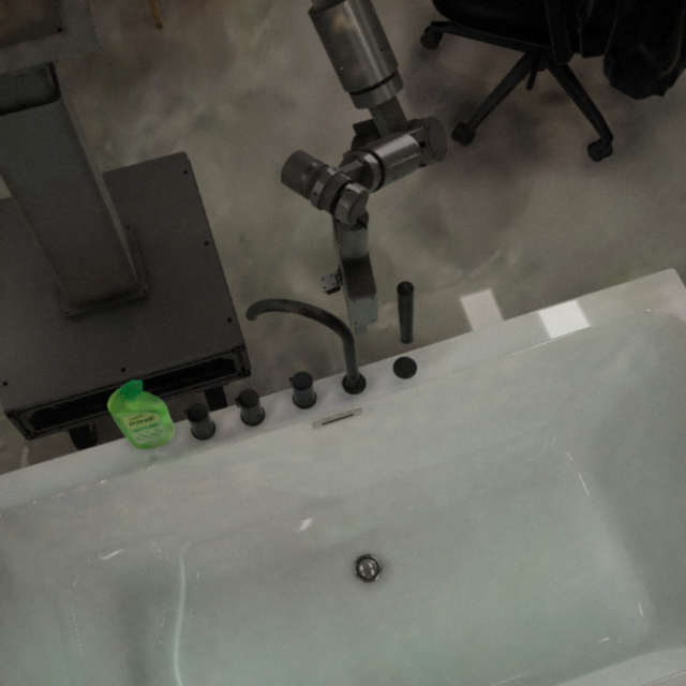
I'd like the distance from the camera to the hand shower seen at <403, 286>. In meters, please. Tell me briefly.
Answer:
1.73 meters or so.
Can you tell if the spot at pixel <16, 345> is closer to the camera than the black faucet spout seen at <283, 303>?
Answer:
No
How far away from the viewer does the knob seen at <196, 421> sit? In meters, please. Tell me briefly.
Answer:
About 1.88 meters.
